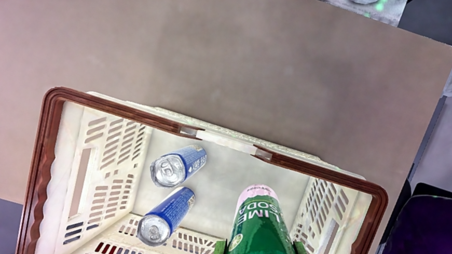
Relative to the jaws, the side-to-side position of the blue can at <152, 234> is 15.9cm to the left.
Moving straight along its axis, the tool tip reaches the level of the blue can at <152, 234> after 12.7cm.
